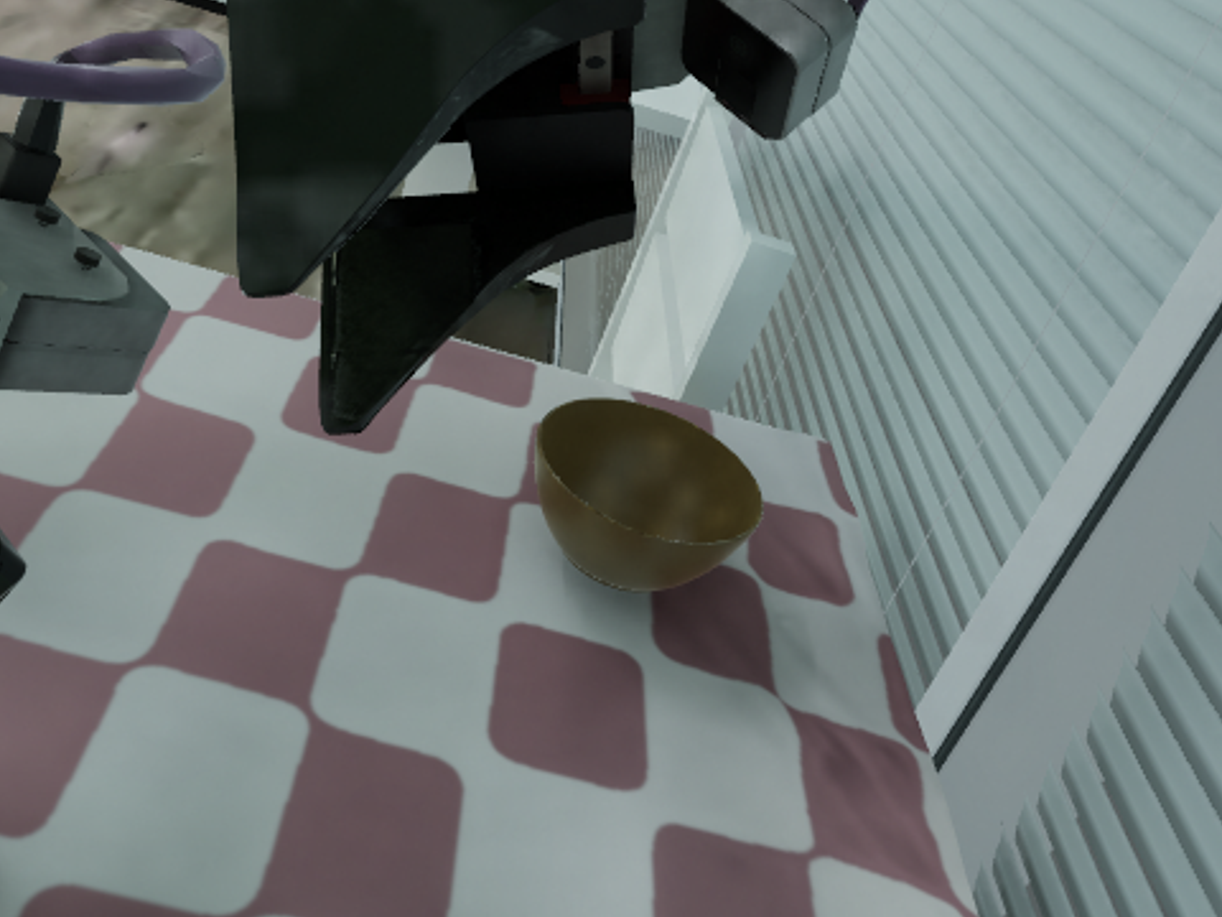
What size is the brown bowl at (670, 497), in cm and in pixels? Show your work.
Actual size ≈ 11.7 cm
Edges: (552, 407), (712, 567)
Size in pixels = sqrt((712 - 552)^2 + (567 - 407)^2) = 226 px
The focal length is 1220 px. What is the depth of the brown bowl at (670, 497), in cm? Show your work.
Distance from the camera = focal length * actual size / size in pixels = 1220 * 11.7 / 226 = 63.2 cm
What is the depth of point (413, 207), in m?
0.394
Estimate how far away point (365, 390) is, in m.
0.364
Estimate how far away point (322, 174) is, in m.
0.284
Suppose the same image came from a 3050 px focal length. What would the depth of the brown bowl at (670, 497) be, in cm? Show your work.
Distance from the camera = focal length * actual size / size in pixels = 3050 * 11.7 / 226 = 157.9 cm
